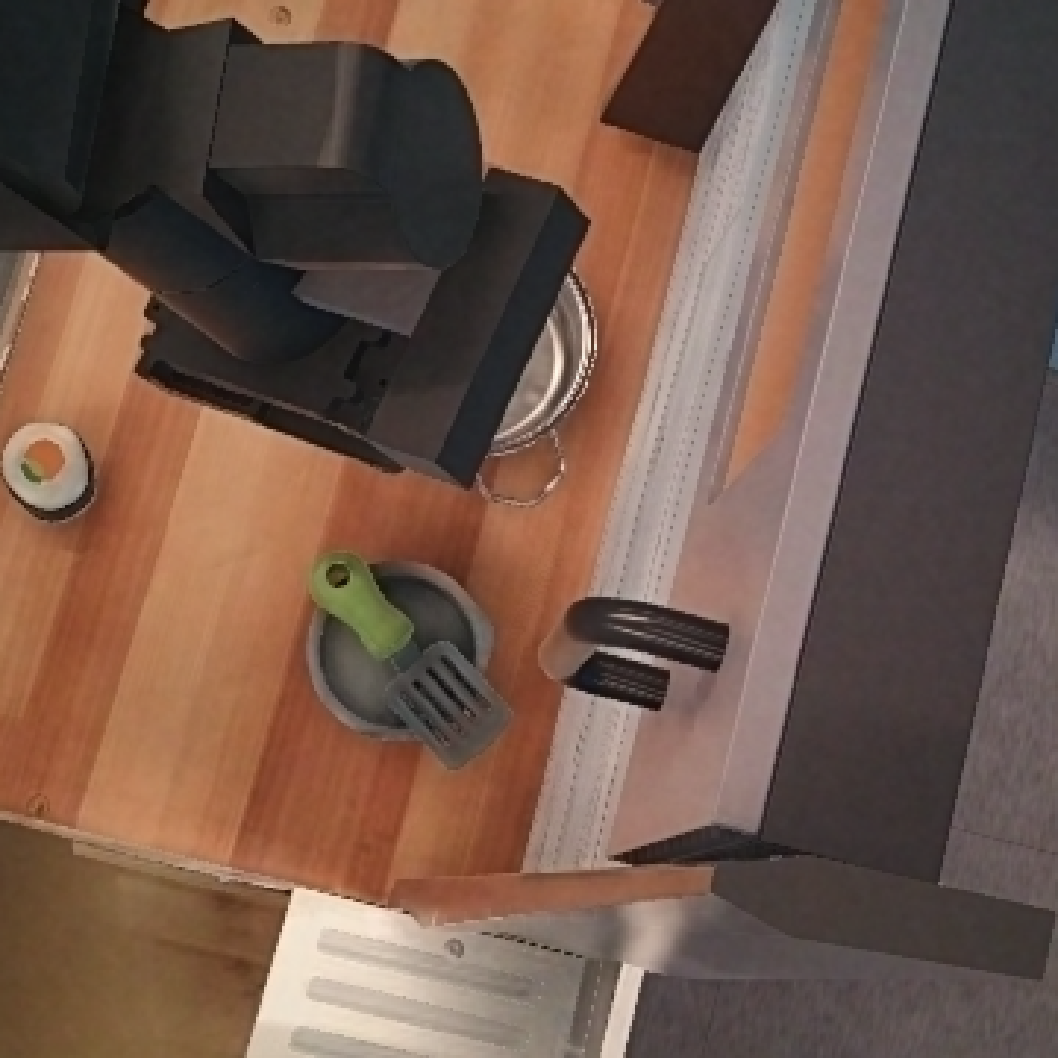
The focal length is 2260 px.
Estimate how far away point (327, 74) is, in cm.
58.4
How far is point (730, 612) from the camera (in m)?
0.442
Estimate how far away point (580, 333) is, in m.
0.889
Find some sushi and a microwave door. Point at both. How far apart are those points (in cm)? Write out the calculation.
Sushi: at (57, 462), depth ≈ 84.3 cm
Microwave door: at (783, 486), depth ≈ 42.0 cm
Gap across the image ≈ 25.2 cm
Depth gap = 84.3 − 42.0 = 42.3 cm
Straight-line distance = √(gap across the image² + depth gap²) = √(25.2² + 42.3²) = 49.2 cm
